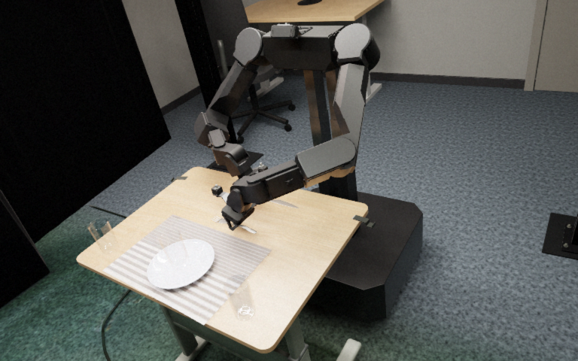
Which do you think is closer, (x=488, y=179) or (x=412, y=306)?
(x=412, y=306)

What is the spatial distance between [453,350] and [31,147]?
2646 mm

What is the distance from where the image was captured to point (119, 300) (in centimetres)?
220.9

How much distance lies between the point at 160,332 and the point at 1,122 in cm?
158.8

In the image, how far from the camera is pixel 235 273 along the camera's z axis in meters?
1.221

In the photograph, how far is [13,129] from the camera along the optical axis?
8.542 ft

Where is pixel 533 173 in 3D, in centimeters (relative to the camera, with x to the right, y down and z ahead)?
(145.2, -4.3, 253.4)

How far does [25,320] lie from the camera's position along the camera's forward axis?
221.6cm

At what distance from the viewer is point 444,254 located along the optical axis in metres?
2.117

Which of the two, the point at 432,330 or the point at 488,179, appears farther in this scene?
the point at 488,179

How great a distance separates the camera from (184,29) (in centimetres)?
267.5

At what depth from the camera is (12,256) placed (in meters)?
2.323

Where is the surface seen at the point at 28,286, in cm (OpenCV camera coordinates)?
(-148.5, 60.7, 242.7)

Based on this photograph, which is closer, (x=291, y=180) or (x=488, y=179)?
(x=291, y=180)

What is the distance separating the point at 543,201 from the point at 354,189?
3.914 feet

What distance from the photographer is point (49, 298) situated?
2329 mm

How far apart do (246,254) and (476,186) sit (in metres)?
1.759
